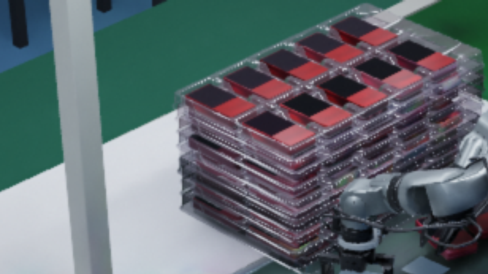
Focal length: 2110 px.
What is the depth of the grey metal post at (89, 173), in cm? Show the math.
Physical span ≈ 5.8 cm
Endpoints: (65, 175), (104, 172)
Span in pixels = √((104 - 65)² + (175 - 172)²) = 39 px
Distance from the camera = focal length × physical span / span in pixels = 2110 × 5.8 / 39 = 313.8 cm
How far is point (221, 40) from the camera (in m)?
4.157
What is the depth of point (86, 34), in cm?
299.8
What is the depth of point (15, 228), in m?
3.567
